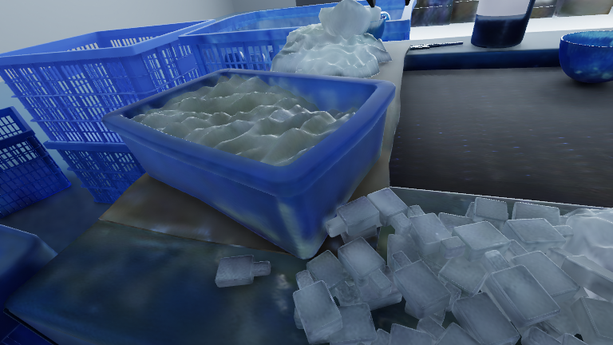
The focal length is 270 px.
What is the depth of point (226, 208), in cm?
18.9
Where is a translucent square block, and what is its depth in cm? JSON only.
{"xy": [531, 309], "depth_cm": 11.4}
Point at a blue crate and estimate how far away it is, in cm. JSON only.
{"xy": [136, 86], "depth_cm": 104.5}
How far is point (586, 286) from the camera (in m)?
0.120
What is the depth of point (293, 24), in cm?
137.6
